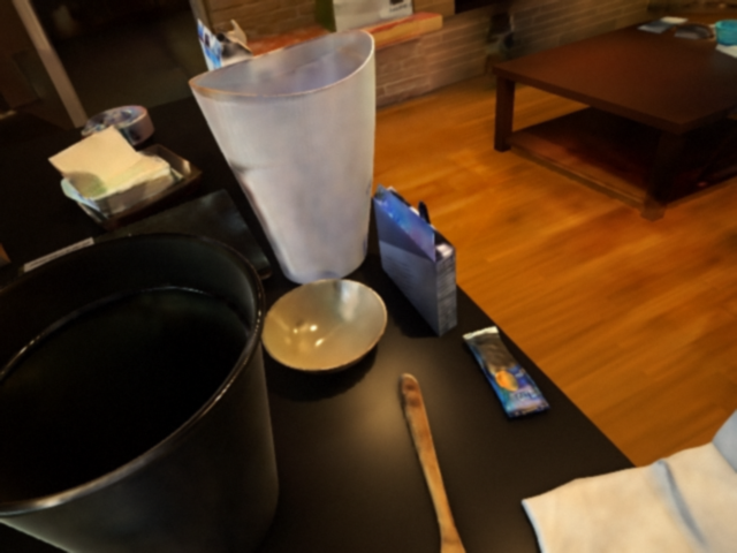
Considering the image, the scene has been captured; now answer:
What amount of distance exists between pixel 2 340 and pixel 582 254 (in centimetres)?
188.4

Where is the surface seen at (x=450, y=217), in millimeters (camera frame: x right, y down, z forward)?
(352, -253, 2256)

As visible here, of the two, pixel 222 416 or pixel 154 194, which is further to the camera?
pixel 154 194

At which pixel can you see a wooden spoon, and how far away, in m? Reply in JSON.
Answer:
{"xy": [449, 539], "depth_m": 0.519}

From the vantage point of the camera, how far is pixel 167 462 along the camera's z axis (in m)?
0.346

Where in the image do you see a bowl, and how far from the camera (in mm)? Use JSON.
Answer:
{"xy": [340, 307], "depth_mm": 766}

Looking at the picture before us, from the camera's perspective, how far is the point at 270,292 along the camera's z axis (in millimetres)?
849

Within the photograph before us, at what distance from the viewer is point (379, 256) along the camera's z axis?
887 millimetres

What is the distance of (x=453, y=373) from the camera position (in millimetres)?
683

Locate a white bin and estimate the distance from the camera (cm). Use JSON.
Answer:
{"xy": [311, 120], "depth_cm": 64.7}

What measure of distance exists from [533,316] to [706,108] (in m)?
0.958

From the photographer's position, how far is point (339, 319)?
764 millimetres

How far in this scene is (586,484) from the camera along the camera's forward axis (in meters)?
0.541

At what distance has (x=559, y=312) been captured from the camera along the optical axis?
1.765 meters

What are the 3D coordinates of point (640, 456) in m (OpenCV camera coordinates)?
(0.698, 0.462, 1.355)

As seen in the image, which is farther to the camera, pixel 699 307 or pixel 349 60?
pixel 699 307

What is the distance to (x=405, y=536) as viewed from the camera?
535 mm

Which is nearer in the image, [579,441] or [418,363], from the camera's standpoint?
[579,441]

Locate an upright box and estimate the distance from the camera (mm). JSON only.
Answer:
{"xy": [416, 242], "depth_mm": 681}

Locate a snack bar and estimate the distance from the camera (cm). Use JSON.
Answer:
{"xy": [518, 402], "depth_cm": 62.6}

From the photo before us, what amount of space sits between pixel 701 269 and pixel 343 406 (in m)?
1.689

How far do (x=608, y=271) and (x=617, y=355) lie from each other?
39.7cm
